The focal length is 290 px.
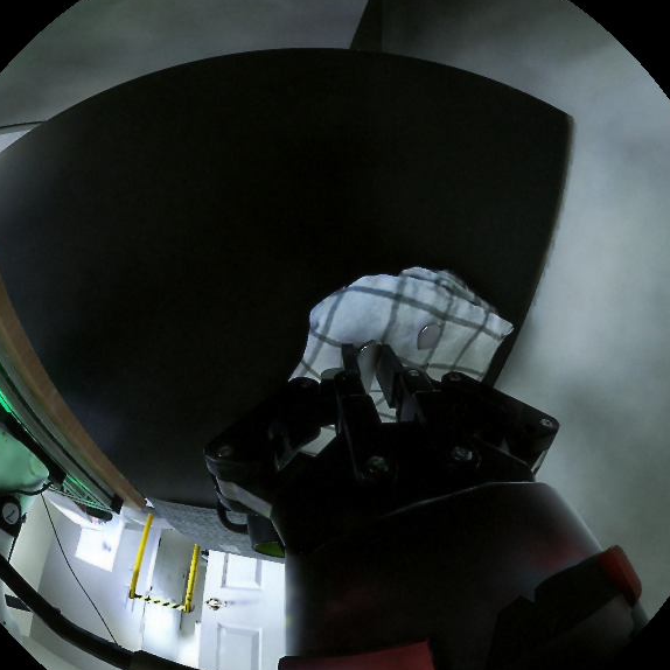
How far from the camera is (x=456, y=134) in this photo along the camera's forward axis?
0.140 metres

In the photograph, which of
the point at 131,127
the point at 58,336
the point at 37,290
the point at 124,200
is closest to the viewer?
the point at 131,127

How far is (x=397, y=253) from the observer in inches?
7.30

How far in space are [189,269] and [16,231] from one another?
0.609ft

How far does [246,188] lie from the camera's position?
0.154 metres

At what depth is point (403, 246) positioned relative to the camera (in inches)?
7.19

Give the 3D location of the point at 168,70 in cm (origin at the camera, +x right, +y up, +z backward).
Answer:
(-9.5, 15.8, -10.2)

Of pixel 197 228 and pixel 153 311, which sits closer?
pixel 197 228

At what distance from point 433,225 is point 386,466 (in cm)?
15.6

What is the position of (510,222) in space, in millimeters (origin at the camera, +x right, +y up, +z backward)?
(125, 81, -173)

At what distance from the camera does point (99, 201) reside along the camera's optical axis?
141mm

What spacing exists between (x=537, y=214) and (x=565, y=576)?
224 mm

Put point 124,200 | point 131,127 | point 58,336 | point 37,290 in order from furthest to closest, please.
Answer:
point 58,336 → point 37,290 → point 124,200 → point 131,127

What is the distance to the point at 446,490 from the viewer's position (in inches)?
2.72

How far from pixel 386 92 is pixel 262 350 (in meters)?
0.200

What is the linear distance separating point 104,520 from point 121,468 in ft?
0.940

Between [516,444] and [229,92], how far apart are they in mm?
218

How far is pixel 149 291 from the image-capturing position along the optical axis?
0.607ft

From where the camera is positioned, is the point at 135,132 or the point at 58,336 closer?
the point at 135,132

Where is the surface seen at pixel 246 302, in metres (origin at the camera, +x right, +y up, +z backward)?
(-0.062, 0.023, -0.199)

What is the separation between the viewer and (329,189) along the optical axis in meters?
0.159

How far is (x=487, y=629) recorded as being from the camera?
19 mm

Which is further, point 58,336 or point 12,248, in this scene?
point 58,336
